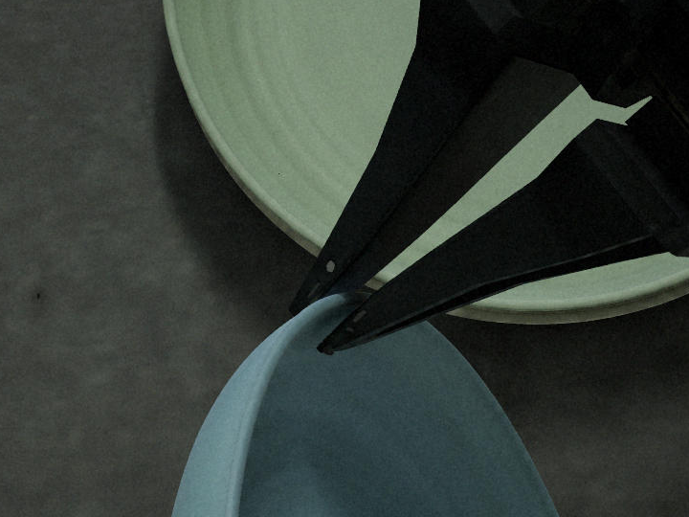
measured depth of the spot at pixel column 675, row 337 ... 58.8cm
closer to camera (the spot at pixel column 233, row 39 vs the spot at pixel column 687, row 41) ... the spot at pixel column 687, row 41
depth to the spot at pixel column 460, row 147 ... 40.9cm
